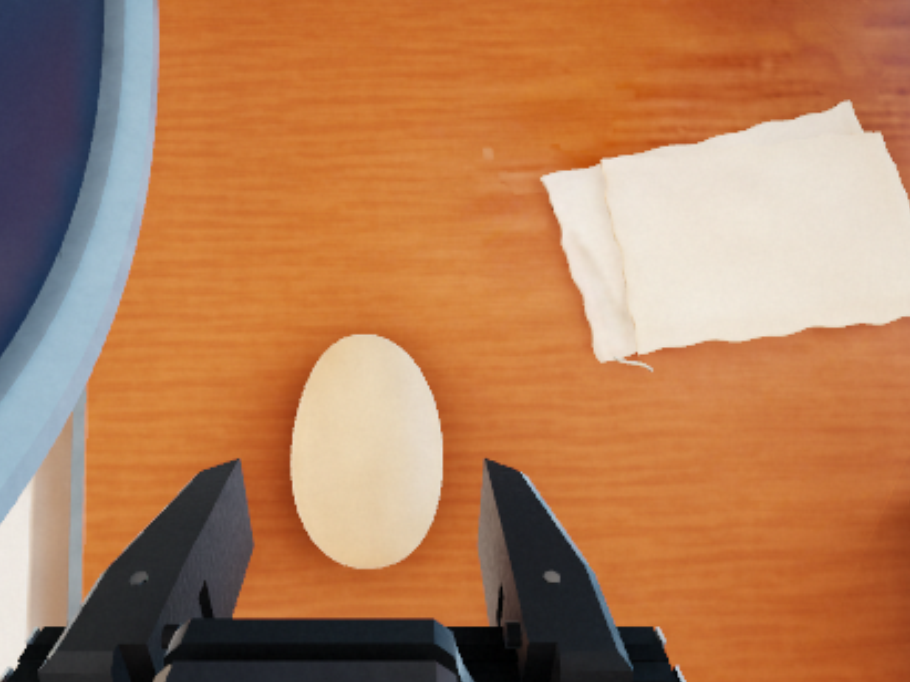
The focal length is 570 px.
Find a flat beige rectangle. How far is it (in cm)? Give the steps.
Pixel: (669, 238)
Edges: (575, 282), (909, 202)
Apparent size = √((909 − 575)² + (282 − 202)²) = 343 px
Actual size ≈ 12.1 cm
Distance from the camera = focal length × actual size ÷ apparent size = 570 × 12.1 ÷ 343 = 20.1 cm
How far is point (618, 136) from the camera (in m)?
0.21
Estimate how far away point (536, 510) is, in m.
0.11
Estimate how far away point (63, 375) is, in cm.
7.8
